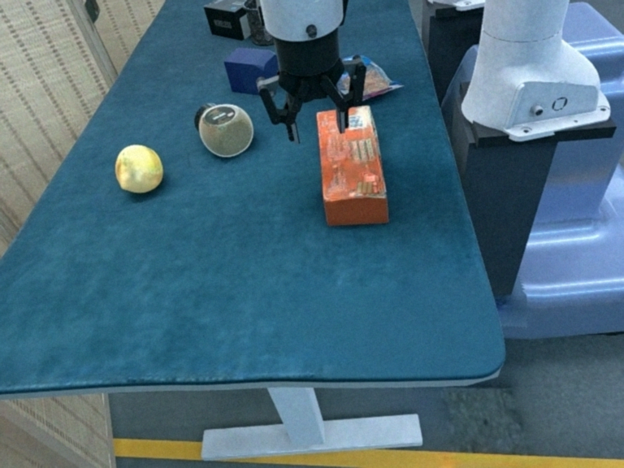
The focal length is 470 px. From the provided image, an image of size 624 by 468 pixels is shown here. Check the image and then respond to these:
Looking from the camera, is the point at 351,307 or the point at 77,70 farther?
the point at 77,70

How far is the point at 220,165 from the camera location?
0.805 meters

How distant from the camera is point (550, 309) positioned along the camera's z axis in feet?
3.516

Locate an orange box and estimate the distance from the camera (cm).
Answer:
(361, 192), 63.5 cm

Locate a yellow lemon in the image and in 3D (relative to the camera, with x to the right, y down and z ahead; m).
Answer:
(133,164), at (-0.281, -0.109, 0.733)

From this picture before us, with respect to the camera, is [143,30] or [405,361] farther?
[143,30]

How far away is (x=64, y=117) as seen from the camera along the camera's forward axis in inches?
43.86

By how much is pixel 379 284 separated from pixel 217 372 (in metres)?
0.222

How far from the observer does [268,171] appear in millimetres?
776

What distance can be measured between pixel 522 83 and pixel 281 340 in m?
0.504

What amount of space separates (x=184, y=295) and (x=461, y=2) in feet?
3.012

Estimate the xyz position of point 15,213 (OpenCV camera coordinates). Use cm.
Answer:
(-70.2, -4.9, 110.0)

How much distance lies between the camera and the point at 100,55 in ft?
3.696

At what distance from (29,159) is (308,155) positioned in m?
0.716

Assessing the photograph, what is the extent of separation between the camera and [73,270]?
26.66 inches

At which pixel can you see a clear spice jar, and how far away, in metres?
[218, 133], 0.773 metres

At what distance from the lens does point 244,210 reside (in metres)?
0.717

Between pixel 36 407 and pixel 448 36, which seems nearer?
pixel 36 407

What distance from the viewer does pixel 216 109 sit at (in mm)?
805

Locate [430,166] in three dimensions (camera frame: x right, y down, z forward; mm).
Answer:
(186, -107, 731)
